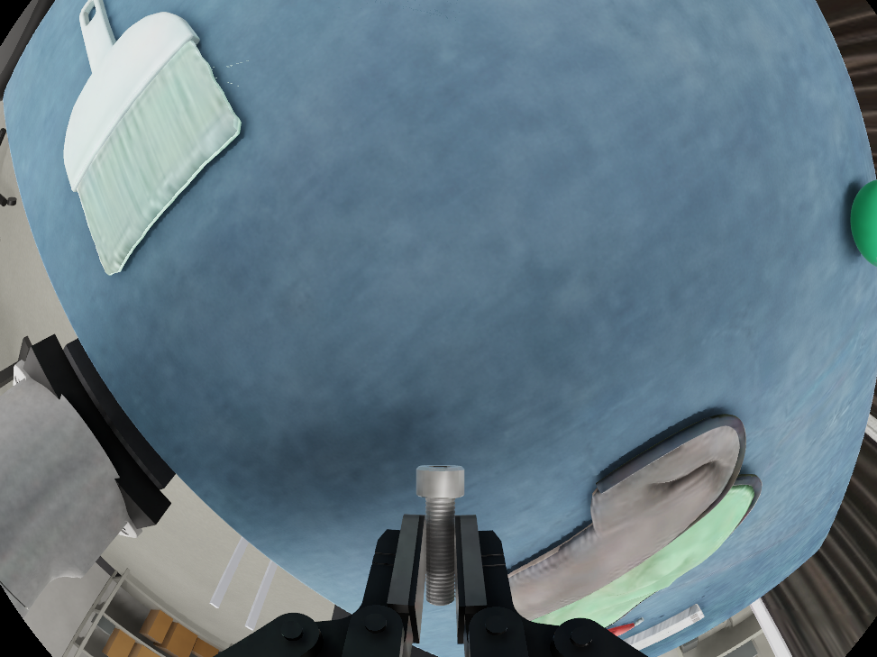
Prompt: Looking at this photo, what's the depth of the hand brush at (110, 141)? (in millimeters)
Response: 114mm

Prompt: How much should the hand move up or down, in its own frame, to line up with the hand brush at (110, 141)? (in millimeters)
Response: 159mm up

Prompt: For the next grasp on the hand brush at (110, 141), shift left or shift right?
Response: left

